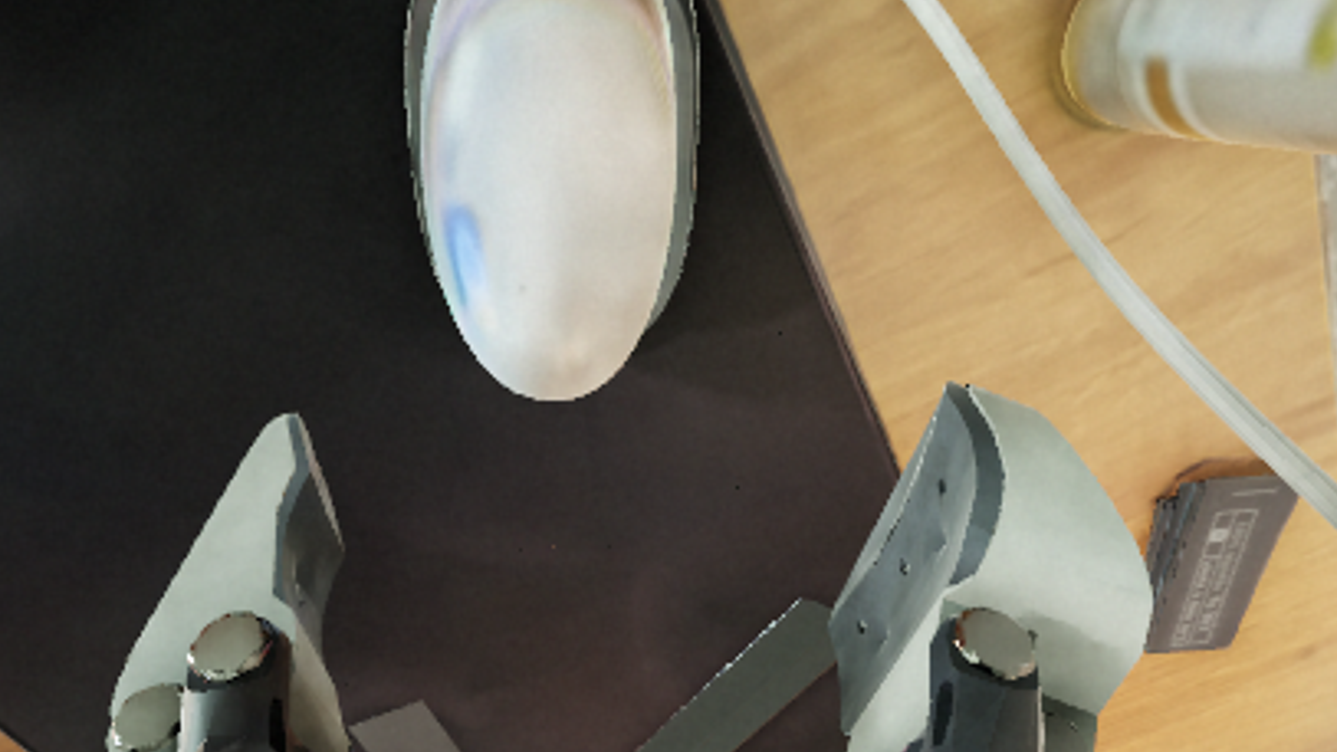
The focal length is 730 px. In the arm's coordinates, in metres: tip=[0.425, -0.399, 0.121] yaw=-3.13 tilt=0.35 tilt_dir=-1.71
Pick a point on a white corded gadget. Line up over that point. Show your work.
White corded gadget: at (527, 110)
Going straight down, the gripper lands at: (597, 359)
Gap right in the picture: about -0.012 m
Gap up in the picture: about 0.048 m
Picture right, in the arm's axes = (cos(yaw), sin(yaw)) = (cos(-3.13), sin(-3.13)) = (-1.000, -0.012)
Picture up, in the arm's axes = (-sin(yaw), cos(yaw)) = (0.012, -1.000)
Move = gap right * picture right + gap up * picture up = -0.012 * (-1.000, -0.012) + 0.048 * (0.012, -1.000) = (0.013, -0.048) m
Target = tip + move = (0.425, -0.399) + (0.013, -0.048) = (0.438, -0.447) m
Length of the move = sqrt(0.013^2 + (-0.048)^2) = 0.050 m
Lined up to begin with (within 0.02 m)? 0.050 >= 0.02, so no
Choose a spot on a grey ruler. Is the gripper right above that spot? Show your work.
Grey ruler: at (698, 737)
Going straight down, the gripper lands at: (597, 359)
Gap right in the picture: about 0.054 m
Gap up in the picture: about -0.230 m
Picture right, in the arm's axes = (cos(yaw), sin(yaw)) = (cos(-3.13), sin(-3.13)) = (-1.000, -0.012)
Picture up, in the arm's axes = (-sin(yaw), cos(yaw)) = (0.012, -1.000)
Move = gap right * picture right + gap up * picture up = 0.054 * (-1.000, -0.012) + (-0.230) * (0.012, -1.000) = (-0.057, 0.229) m
Target = tip + move = (0.425, -0.399) + (-0.057, 0.229) = (0.368, -0.170) m
Length of the move = sqrt((-0.057)^2 + 0.229^2) = 0.236 m
Lined up (within 0.02 m)? 0.236 >= 0.02, so no
